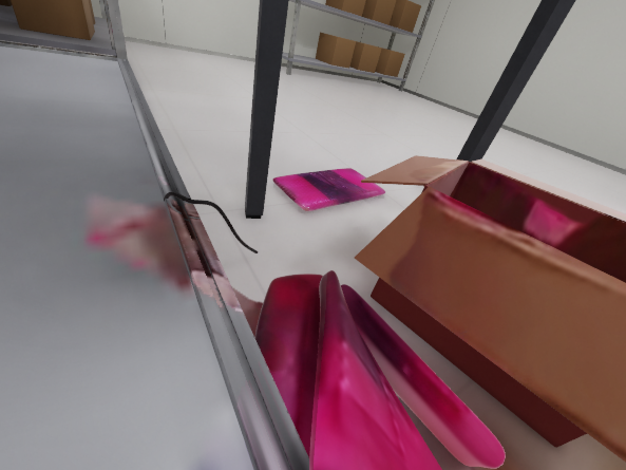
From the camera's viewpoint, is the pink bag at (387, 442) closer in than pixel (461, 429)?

Yes.

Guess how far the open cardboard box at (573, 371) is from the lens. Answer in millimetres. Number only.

314

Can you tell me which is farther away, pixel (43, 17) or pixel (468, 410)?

pixel (43, 17)

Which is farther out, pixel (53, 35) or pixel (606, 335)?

pixel (53, 35)

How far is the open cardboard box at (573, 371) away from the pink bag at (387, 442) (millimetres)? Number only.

234

